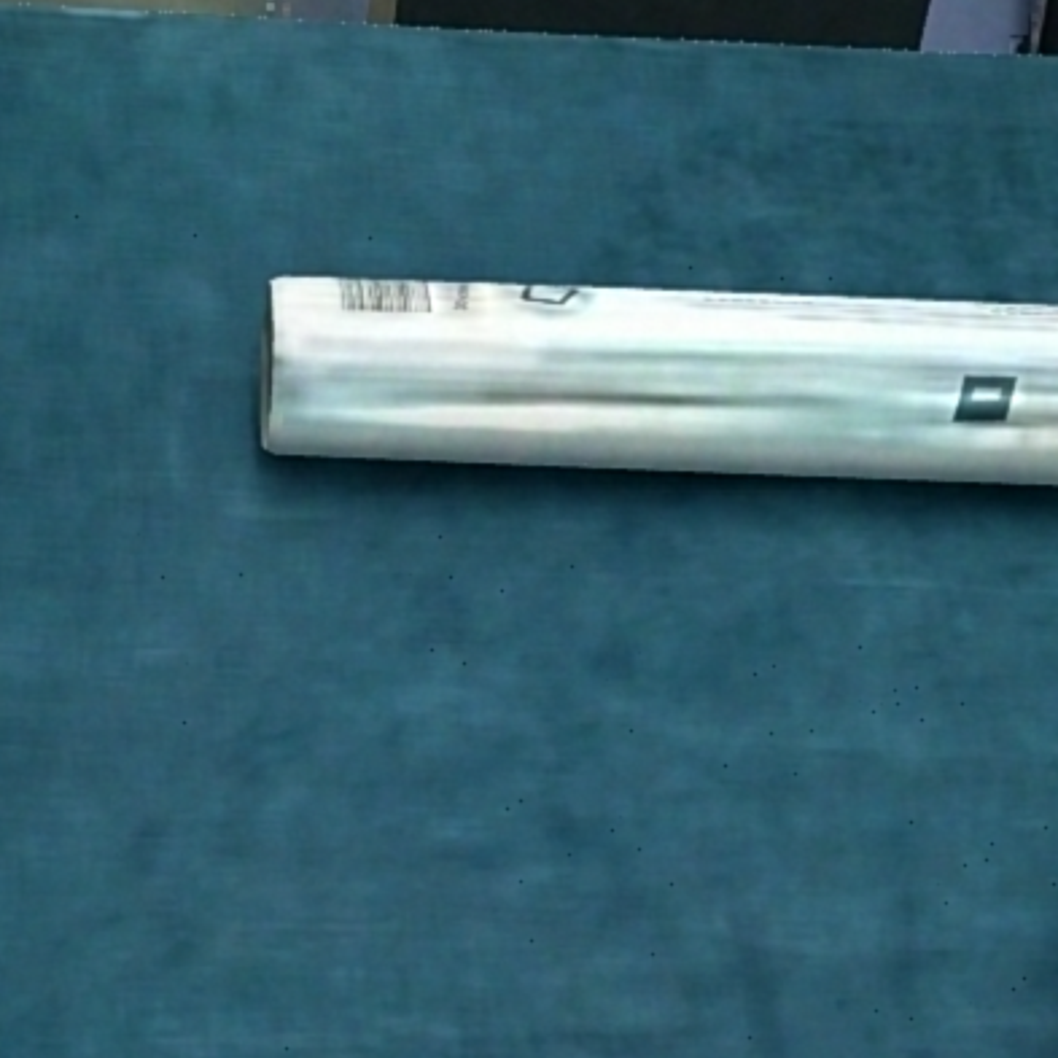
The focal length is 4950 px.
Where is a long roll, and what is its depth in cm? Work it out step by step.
Position in the image: (940, 356)
Edge pixels: (980, 481), (986, 304)
Size in the image = sqrt((986 - 980)^2 + (481 - 304)^2) = 177 px
True size ≈ 3.7 cm
Depth = focal length * true size / size in the image = 4950 * 3.7 / 177 = 103.5 cm
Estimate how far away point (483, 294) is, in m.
1.017
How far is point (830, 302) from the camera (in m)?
1.032
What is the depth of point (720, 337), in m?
1.019
